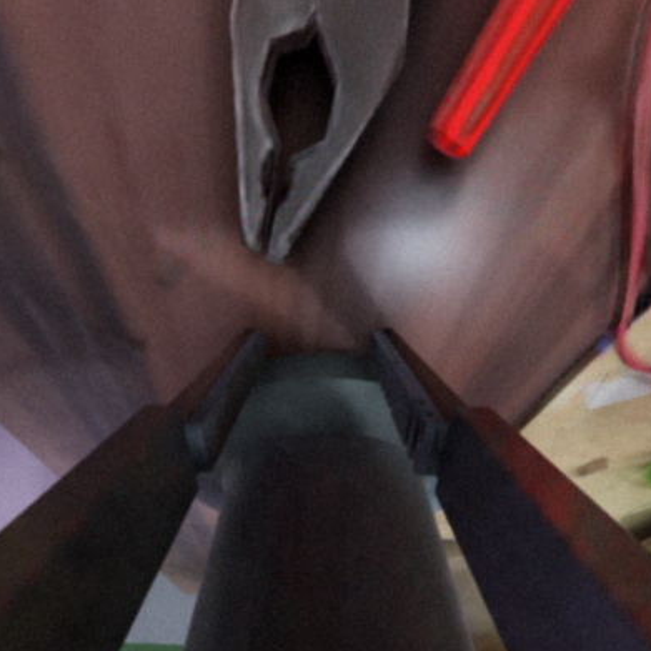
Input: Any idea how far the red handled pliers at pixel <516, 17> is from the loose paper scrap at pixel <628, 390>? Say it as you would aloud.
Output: Five inches.
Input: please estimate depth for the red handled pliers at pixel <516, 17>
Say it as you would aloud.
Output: Two inches.
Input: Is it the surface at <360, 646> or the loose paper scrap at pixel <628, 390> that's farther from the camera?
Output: The loose paper scrap at pixel <628, 390>.
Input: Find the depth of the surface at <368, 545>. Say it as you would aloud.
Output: Three inches.
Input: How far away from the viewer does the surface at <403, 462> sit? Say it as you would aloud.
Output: Four inches.
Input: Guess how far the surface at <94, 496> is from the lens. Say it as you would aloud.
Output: One inch.
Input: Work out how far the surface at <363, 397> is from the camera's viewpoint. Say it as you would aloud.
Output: Four inches.
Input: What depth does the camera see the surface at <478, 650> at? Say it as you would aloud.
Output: Seven inches.
